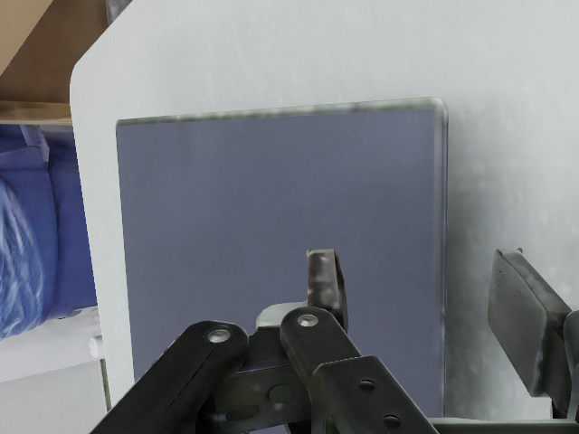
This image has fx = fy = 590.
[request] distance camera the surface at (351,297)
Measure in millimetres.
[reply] 259
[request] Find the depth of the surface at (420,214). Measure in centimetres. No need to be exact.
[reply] 22
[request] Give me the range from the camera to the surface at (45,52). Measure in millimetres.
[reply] 1335
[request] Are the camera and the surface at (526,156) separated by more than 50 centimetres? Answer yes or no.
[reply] No.
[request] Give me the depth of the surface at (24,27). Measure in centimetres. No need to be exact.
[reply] 84
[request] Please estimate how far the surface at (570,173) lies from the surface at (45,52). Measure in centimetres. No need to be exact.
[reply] 133
